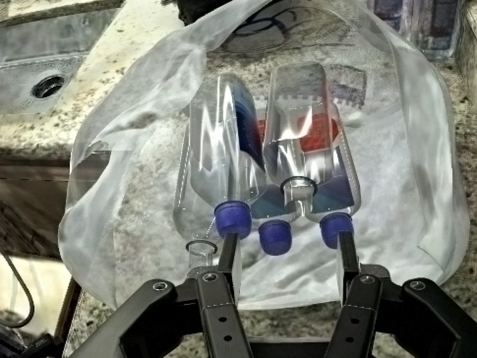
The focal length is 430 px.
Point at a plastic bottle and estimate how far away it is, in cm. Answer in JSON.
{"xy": [216, 139], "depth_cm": 38.2}
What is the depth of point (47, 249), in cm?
89.6
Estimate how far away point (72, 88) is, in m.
0.670
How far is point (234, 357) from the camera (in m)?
0.110
